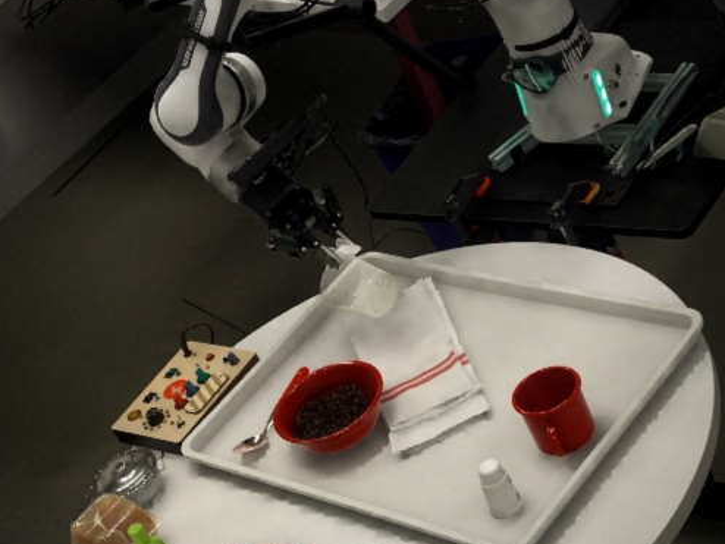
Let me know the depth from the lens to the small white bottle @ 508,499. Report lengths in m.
Measured from the camera, the small white bottle @ 508,499 is 2.52 metres away.
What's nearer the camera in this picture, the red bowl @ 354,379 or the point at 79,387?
Of the red bowl @ 354,379 and the point at 79,387, nearest the camera position is the red bowl @ 354,379.
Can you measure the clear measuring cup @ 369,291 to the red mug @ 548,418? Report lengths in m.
distance from the clear measuring cup @ 369,291 to the red mug @ 548,418 is roughly 0.39 metres
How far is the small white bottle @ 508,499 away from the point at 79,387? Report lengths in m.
The 3D distance between the small white bottle @ 508,499 and the point at 79,387 comes to 2.23 metres.
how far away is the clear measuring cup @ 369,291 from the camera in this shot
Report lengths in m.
From where the picture was taken, the clear measuring cup @ 369,291 is about 2.83 metres away.
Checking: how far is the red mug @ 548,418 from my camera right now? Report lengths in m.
In camera coordinates, the red mug @ 548,418 has a depth of 2.54 metres.
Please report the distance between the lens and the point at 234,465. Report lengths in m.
The point at 234,465 appears at a camera distance of 2.81 metres.
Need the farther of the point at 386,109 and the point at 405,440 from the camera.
As for the point at 386,109 and the point at 405,440, the farther away is the point at 386,109.
